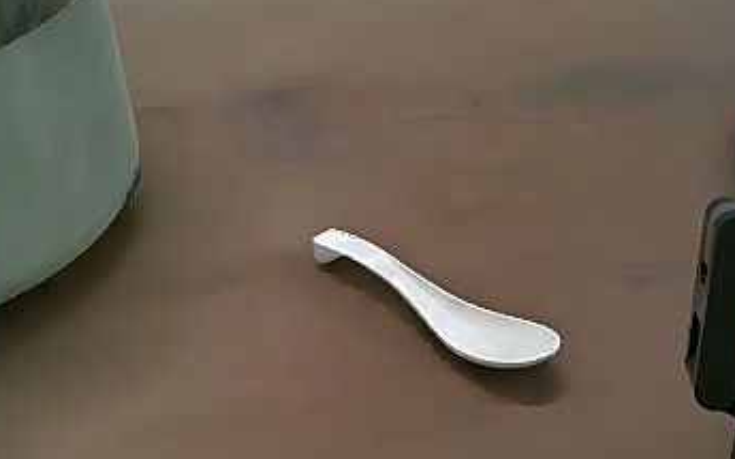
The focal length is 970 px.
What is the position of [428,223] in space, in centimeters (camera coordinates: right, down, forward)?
(3.2, -0.3, 51.6)

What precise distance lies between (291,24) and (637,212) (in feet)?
1.025

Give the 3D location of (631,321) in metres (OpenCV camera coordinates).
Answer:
(0.123, 0.043, 0.453)

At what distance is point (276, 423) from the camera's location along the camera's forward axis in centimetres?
40.3

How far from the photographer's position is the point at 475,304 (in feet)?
1.520

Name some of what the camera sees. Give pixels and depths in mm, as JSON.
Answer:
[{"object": "white spoon", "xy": [477, 340], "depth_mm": 440}]

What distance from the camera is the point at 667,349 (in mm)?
438

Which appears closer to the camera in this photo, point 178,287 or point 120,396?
point 120,396

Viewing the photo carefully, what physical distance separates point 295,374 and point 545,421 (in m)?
0.110

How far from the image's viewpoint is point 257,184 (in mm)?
548

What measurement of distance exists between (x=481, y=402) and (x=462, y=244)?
0.363 ft

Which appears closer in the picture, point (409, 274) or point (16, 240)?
point (16, 240)

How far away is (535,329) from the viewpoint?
430mm

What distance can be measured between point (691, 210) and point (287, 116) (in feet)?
0.809

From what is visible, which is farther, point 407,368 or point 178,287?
point 178,287

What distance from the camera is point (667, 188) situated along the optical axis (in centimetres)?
54.0

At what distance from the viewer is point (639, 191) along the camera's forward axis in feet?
1.767

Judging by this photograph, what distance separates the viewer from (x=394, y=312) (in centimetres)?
45.9
